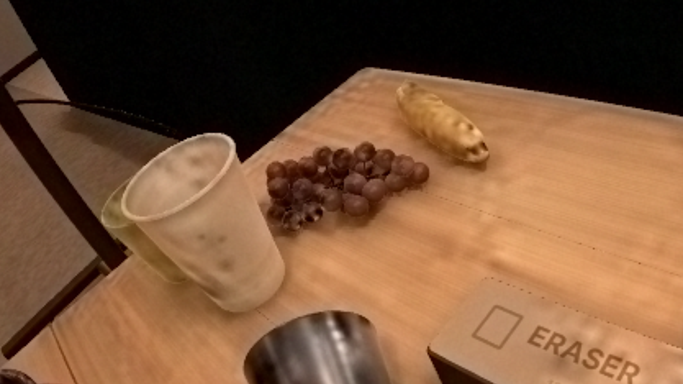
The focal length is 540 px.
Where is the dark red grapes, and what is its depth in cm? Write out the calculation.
Pixel: (354, 168)
Edges: (270, 197), (424, 163)
Size in the image = √((424 − 270)² + (197 − 163)²) = 158 px
Physical size ≈ 12.1 cm
Depth = focal length × physical size ÷ size in the image = 540 × 12.1 ÷ 158 = 41.4 cm
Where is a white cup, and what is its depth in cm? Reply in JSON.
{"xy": [225, 225], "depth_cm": 32.7}
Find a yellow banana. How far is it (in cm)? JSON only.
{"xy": [418, 112], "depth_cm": 45.0}
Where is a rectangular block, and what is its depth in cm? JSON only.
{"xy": [533, 361], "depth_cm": 22.1}
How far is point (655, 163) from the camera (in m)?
0.334
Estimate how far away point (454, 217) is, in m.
0.374
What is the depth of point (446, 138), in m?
0.414
